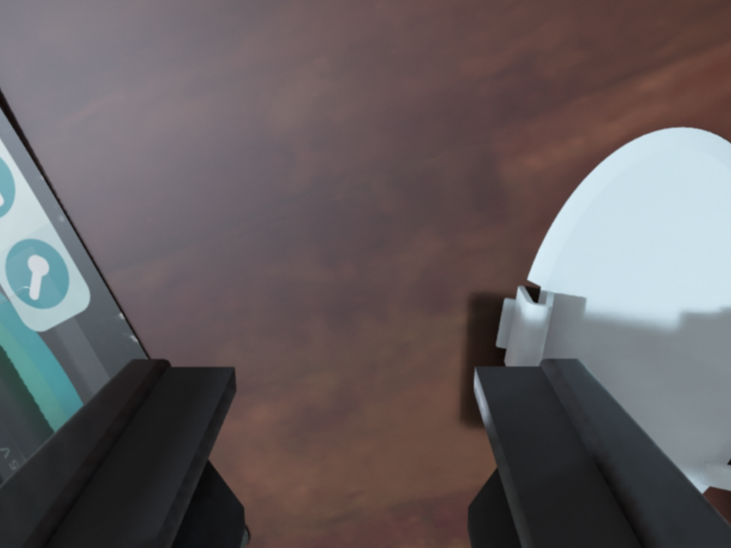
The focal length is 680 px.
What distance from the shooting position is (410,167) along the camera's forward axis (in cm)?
10.9

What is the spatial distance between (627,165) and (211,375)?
66mm

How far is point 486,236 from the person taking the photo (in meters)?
0.109

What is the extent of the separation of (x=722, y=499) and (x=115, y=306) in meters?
0.110

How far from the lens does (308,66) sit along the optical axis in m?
0.109

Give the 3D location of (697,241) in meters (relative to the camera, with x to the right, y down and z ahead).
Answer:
(0.049, -0.005, 0.100)

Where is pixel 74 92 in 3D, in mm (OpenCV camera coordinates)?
(-50, -31, 119)

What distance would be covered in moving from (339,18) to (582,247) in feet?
0.168

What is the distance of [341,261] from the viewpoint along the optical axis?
11.5cm

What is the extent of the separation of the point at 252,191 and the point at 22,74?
4.6cm

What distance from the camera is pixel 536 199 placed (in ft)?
0.346

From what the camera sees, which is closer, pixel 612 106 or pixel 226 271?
pixel 612 106

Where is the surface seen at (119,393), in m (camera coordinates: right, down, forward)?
(-0.025, 0.012, 0.069)

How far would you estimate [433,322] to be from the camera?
0.114 m

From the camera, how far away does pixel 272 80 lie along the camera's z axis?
0.110m

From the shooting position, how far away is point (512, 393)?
7.1 cm

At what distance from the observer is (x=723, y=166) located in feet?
0.318

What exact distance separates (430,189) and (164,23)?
0.051 m

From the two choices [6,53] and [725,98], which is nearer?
[725,98]

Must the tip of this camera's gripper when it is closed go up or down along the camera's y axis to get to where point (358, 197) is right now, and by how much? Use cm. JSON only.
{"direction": "up", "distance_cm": 3.4}

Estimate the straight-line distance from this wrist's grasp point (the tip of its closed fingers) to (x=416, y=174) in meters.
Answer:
0.048

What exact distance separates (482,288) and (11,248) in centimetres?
8.7

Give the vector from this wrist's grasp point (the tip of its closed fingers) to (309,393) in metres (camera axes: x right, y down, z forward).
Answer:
(-0.009, 0.000, 0.043)

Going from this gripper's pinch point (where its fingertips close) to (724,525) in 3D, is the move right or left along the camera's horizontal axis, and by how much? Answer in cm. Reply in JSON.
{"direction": "right", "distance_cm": 2.7}

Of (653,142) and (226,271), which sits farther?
(226,271)
